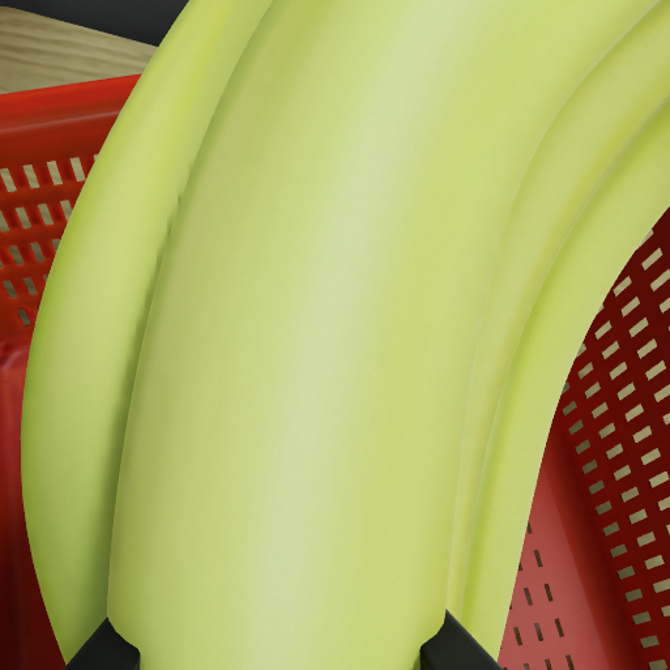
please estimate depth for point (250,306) 8.3 cm
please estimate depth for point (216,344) 8.4 cm
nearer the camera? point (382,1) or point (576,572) Point (382,1)
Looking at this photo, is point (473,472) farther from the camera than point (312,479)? Yes
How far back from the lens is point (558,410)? 33.6 cm
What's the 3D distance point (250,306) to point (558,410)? 27.0 cm
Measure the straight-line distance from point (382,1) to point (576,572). 27.3 cm
